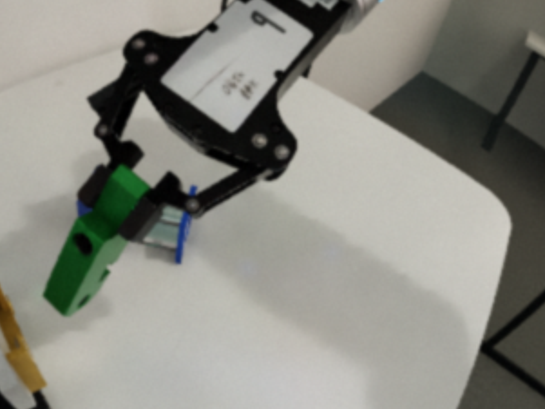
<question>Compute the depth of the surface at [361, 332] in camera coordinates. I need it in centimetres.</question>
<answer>32 centimeters</answer>
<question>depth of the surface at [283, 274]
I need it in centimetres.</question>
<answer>34 centimeters</answer>
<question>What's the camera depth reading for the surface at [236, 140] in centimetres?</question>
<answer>16 centimeters</answer>
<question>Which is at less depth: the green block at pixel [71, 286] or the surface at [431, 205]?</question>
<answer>the green block at pixel [71, 286]</answer>
